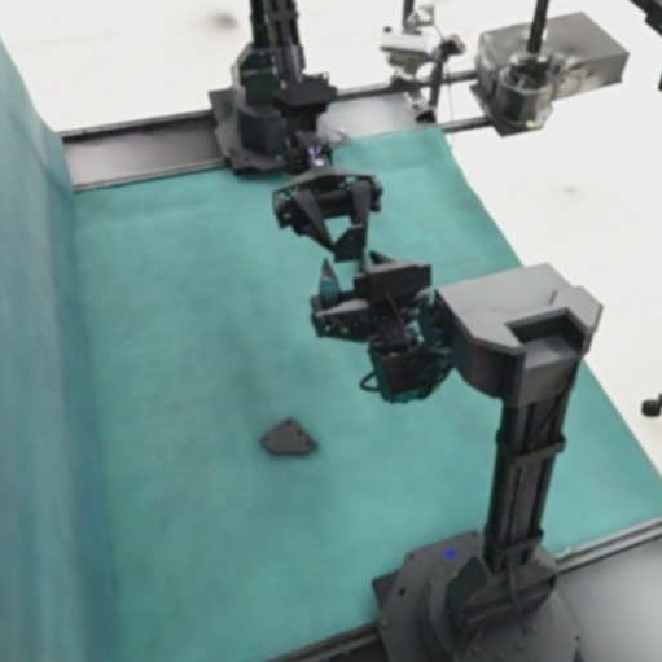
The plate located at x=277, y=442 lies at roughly 858 millimetres from the camera.
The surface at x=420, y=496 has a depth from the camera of 812 millimetres.
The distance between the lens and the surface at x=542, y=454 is 437 millimetres.
